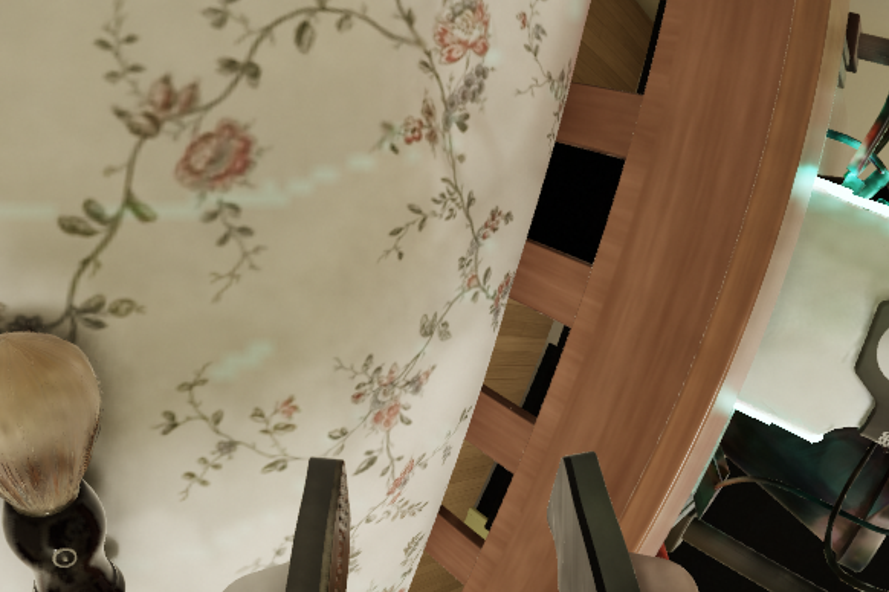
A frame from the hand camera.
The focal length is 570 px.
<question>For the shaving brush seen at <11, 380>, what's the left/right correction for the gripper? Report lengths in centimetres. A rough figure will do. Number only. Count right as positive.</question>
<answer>-11</answer>
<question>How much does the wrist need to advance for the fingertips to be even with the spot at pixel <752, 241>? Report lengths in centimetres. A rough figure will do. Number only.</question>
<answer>11</answer>
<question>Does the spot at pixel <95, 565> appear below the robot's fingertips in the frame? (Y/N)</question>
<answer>Y</answer>
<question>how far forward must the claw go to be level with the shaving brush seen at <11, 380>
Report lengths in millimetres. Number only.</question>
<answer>16</answer>
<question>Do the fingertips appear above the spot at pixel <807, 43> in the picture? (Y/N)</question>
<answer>N</answer>
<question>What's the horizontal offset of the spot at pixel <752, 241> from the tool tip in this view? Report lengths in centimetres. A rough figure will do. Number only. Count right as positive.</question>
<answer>14</answer>
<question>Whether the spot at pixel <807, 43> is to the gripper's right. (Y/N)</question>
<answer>Y</answer>
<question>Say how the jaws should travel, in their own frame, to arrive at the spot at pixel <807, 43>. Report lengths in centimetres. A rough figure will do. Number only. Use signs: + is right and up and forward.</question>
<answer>[16, 9, 14]</answer>
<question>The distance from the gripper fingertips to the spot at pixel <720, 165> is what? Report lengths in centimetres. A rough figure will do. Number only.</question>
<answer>22</answer>
